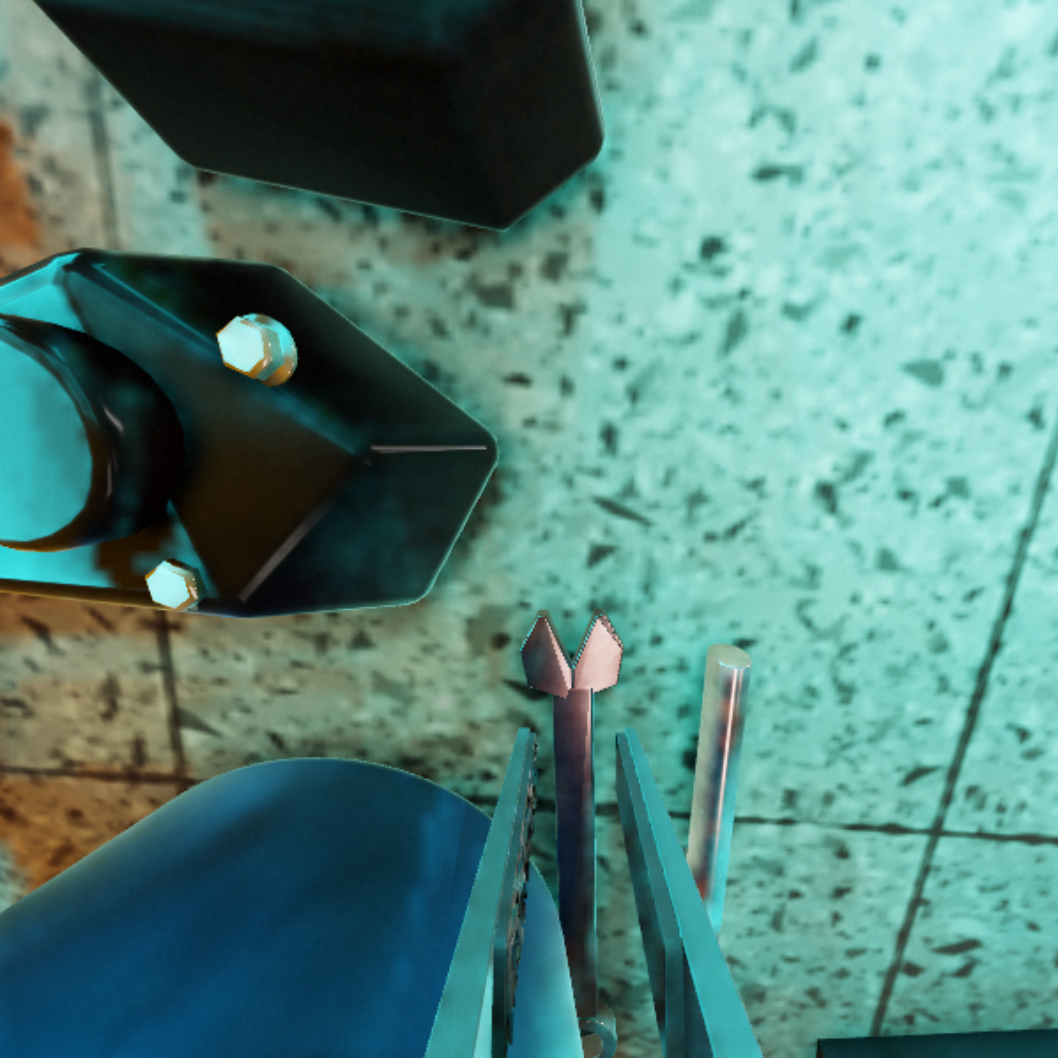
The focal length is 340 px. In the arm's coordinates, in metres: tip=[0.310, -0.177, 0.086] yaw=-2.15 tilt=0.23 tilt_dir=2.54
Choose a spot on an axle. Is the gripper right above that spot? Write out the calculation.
Axle: at (710, 850)
Going straight down, the gripper lands at: (576, 722)
Error right in the image ≈ 0.048 m
Error up in the image ≈ -0.043 m
Image right, in the arm's axes = (cos(yaw), sin(yaw)) = (cos(-2.15), sin(-2.15)) = (-0.547, -0.837)
Image up, in the arm's axes = (-sin(yaw), cos(yaw)) = (0.837, -0.547)
Move = error right × image right + error up × image up = 0.048 × (-0.547, -0.837) + (-0.043) × (0.837, -0.547) = (-0.062, -0.017) m
Target = tip + move = (0.310, -0.177) + (-0.062, -0.017) = (0.248, -0.194) m
Distance to move = √((-0.062)² + (-0.017)²) = 0.064 m
Lined up (within 0.02 m)? 0.064 ≥ 0.02, so no
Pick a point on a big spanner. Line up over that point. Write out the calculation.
Big spanner: at (536, 650)
Going straight down, the gripper lands at: (576, 722)
Error right in the image ≈ -0.014 m
Error up in the image ≈ 0.029 m
Image right, in the arm's axes = (cos(yaw), sin(yaw)) = (cos(-2.15), sin(-2.15)) = (-0.547, -0.837)
Image up, in the arm's axes = (-sin(yaw), cos(yaw)) = (0.837, -0.547)
Move = error right × image right + error up × image up = -0.014 × (-0.547, -0.837) + 0.029 × (0.837, -0.547) = (0.032, -0.004) m
Target = tip + move = (0.310, -0.177) + (0.032, -0.004) = (0.342, -0.181) m
Distance to move = √(0.032² + (-0.004)²) = 0.032 m
Lined up before the move (within 0.02 m)? 0.032 ≥ 0.02, so no
